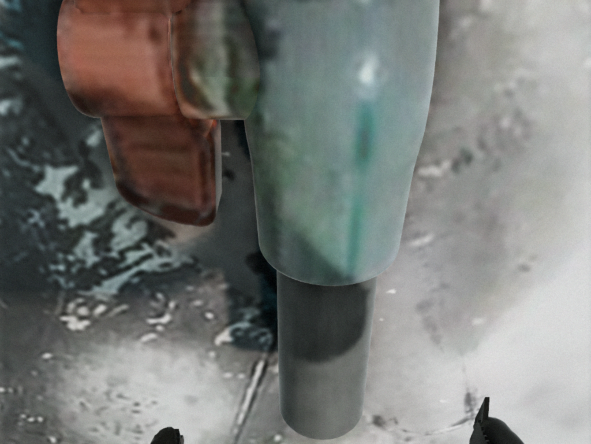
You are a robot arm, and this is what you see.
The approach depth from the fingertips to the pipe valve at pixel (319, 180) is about 20 millimeters.
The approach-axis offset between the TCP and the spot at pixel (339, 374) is 25 millimeters.
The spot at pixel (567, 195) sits 81 millimeters from the gripper's fingertips.
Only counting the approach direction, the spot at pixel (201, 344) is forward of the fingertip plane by 53 millimeters.
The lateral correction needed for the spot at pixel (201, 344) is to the left.
